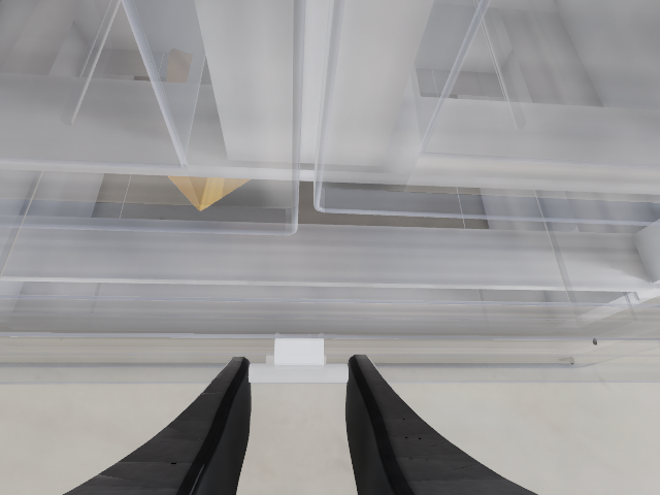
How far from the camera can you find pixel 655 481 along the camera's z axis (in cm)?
20.9

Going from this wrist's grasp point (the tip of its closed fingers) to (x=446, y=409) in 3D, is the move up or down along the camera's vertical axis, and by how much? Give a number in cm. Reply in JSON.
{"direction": "down", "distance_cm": 4.9}

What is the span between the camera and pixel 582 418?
0.723 feet

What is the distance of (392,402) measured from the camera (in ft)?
0.295

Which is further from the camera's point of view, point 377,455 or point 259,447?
point 259,447

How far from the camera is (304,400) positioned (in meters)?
0.211

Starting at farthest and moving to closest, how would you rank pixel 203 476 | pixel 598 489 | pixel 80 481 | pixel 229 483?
pixel 598 489 → pixel 80 481 → pixel 229 483 → pixel 203 476

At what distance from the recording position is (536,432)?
21.5cm

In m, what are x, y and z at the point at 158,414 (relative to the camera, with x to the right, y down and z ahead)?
(-0.090, 0.087, 0.201)

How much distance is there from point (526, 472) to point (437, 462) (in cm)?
18.0

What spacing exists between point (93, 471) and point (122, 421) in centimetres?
2.4

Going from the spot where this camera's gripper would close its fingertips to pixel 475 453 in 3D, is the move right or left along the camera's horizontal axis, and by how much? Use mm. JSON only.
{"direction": "right", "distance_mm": 87}

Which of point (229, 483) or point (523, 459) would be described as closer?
point (229, 483)

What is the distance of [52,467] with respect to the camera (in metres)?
0.186

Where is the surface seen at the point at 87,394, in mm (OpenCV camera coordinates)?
(-128, 78, 202)

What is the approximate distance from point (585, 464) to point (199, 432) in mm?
225

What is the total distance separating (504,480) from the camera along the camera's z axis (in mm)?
63

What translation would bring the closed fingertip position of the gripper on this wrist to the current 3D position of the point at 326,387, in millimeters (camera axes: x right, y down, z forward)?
(8, 37, 95)

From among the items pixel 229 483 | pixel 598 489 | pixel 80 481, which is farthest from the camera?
pixel 598 489

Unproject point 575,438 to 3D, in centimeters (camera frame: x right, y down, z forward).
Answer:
(13.6, 10.6, 21.5)

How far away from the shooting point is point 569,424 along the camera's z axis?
21.8 centimetres

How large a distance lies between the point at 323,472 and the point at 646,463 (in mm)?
177

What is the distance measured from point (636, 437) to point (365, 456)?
0.216 m

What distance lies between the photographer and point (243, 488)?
189 mm

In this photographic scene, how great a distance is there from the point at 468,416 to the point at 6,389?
247 millimetres

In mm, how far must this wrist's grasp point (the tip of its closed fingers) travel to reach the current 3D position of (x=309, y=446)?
102

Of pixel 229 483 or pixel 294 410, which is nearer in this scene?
pixel 229 483
